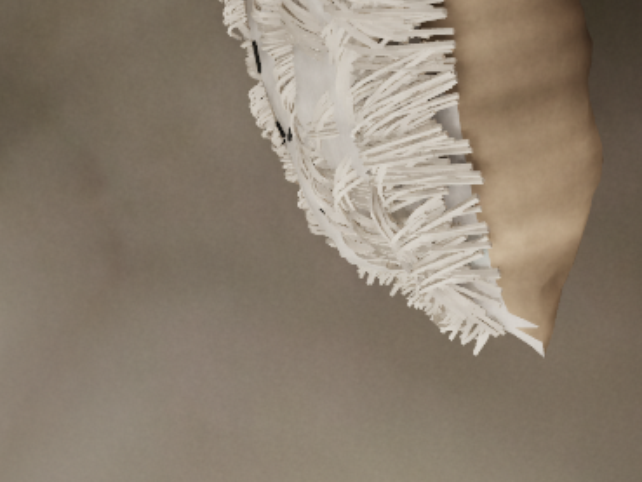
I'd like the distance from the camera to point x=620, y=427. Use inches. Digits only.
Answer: 43.4
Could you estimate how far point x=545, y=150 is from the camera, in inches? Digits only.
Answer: 25.5
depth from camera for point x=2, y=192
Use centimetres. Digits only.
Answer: 104.7
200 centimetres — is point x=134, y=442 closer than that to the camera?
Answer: Yes
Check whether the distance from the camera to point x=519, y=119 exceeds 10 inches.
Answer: Yes
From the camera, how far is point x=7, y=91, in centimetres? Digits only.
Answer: 103.5
